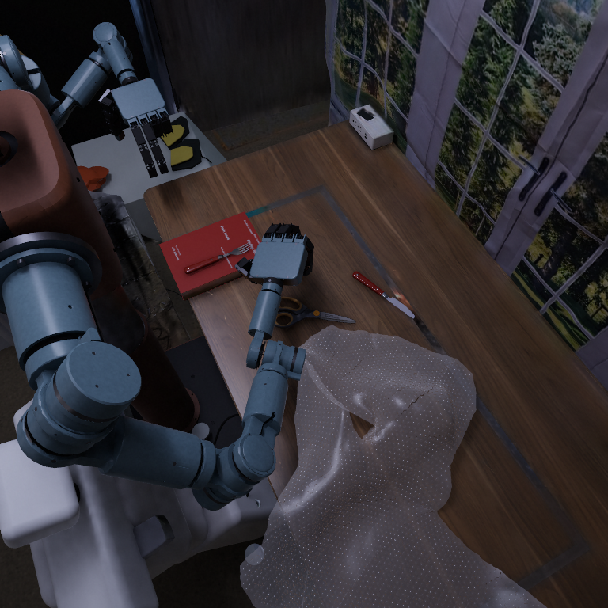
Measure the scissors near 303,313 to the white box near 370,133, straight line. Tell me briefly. About 0.61 m.
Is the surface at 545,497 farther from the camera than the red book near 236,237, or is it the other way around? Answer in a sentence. I'd go with the red book near 236,237.
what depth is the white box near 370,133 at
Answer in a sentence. The camera is 1.47 m from the white box near 370,133.
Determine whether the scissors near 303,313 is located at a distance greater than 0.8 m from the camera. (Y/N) Y
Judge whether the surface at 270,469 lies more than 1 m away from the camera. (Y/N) N
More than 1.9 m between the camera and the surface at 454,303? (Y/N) N
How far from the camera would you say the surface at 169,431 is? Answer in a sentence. The depth is 0.74 m.
